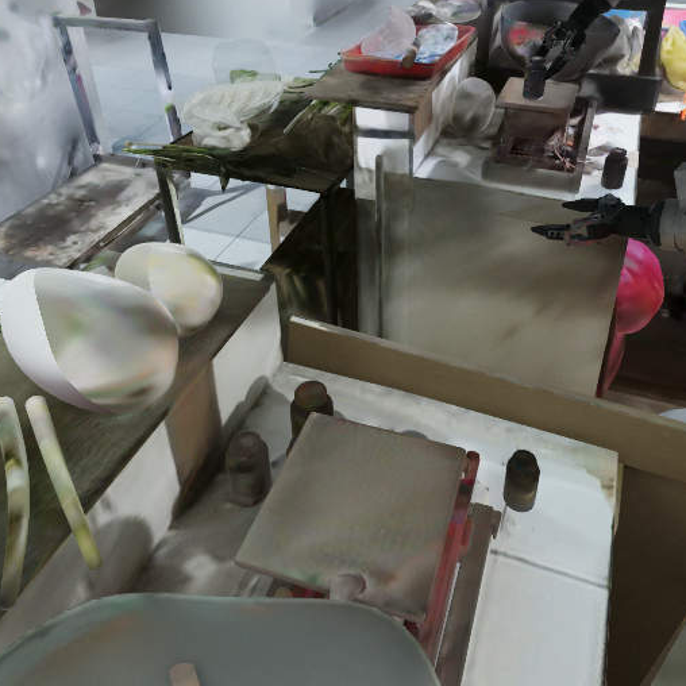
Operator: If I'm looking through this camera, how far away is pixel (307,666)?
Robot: I'd estimate 20.1 inches.
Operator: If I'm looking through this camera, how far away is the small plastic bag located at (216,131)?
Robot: I'd estimate 72.2 inches.
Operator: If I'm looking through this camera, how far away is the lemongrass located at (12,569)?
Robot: I'd estimate 23.2 inches.
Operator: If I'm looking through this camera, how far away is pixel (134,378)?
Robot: I'd estimate 28.6 inches.
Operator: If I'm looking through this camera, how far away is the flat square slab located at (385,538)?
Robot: I'd estimate 24.7 inches.
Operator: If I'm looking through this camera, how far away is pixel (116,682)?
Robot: I'd estimate 20.4 inches.
